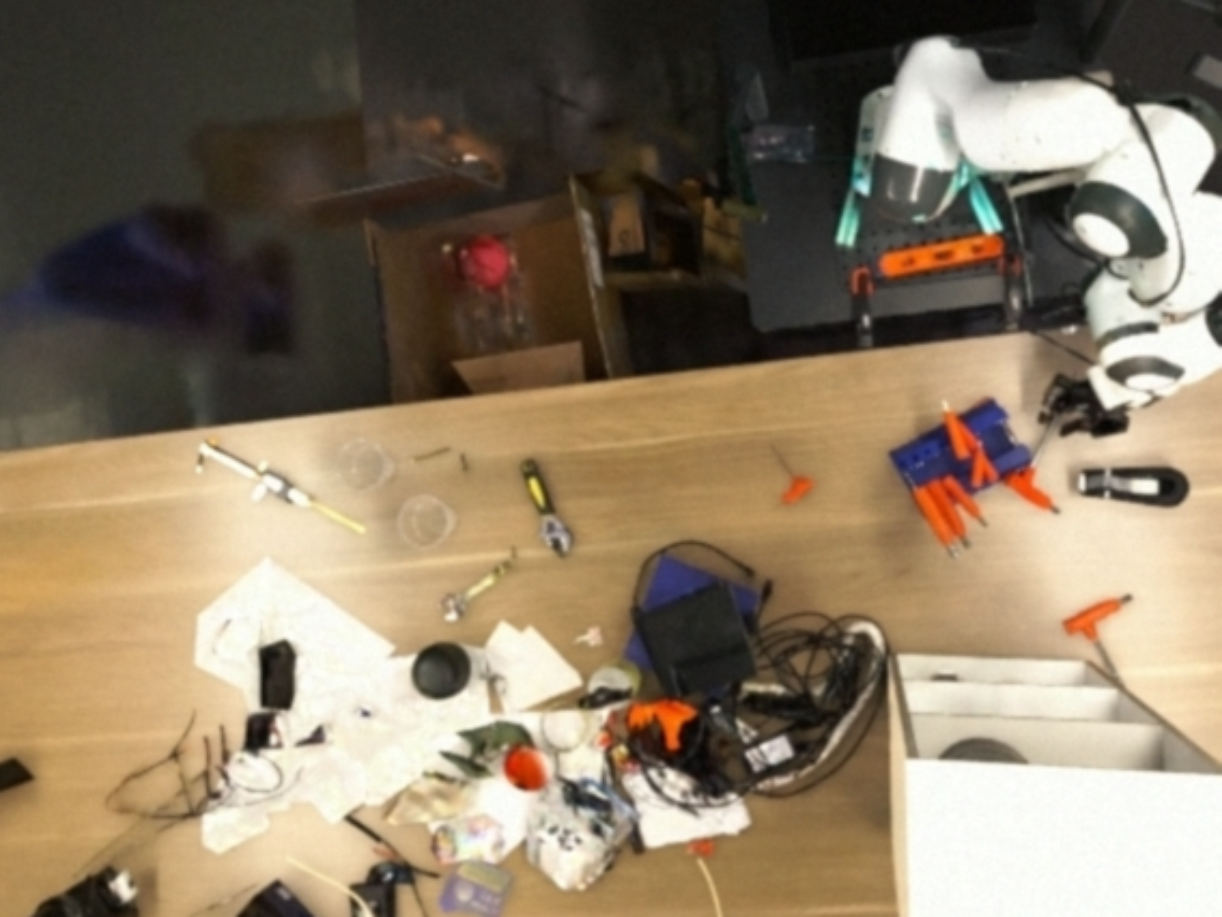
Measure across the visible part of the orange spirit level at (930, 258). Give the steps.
True size ~ 22.2 cm
Opposite edges: (871, 270), (1015, 242)
Apparent size = sqrt((1015 - 871)**2 + (270 - 242)**2) = 147 px
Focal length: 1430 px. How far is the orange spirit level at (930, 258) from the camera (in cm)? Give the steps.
Distance = focal length * true size / apparent size = 1430 * 22.2 / 147 = 216.0 cm
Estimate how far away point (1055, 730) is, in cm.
169.7
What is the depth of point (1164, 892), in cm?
138.5
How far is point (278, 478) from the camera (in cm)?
258.5
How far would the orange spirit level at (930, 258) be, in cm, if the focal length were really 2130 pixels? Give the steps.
Distance = focal length * true size / apparent size = 2130 * 22.2 / 147 = 321.7 cm
